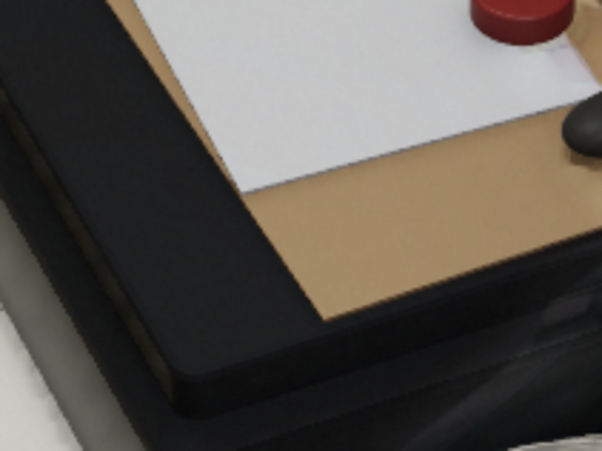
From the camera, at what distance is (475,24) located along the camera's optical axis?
218.2 cm

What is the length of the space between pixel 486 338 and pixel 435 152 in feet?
0.368

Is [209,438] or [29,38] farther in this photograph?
[29,38]

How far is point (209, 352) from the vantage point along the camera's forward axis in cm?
201.3

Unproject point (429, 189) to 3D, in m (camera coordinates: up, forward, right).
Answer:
(0.019, 2.094, 0.068)

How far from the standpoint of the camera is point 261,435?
2028 millimetres

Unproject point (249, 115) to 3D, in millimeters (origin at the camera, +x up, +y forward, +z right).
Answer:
(59, 2137, -28)

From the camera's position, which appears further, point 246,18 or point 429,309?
point 246,18

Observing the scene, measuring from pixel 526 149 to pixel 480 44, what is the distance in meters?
0.087

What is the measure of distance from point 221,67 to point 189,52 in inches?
0.85

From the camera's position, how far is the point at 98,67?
7.154 ft

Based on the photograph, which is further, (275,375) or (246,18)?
(246,18)

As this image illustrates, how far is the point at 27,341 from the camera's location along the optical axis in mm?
2227

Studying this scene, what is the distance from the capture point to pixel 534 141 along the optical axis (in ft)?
6.957

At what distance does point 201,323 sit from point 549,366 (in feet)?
0.622

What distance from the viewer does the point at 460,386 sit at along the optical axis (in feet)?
6.765

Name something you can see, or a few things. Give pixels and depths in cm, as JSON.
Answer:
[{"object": "large black box", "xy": [78, 169], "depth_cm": 211.8}, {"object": "brown envelope", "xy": [409, 238], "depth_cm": 206.7}]

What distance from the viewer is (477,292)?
6.717 feet
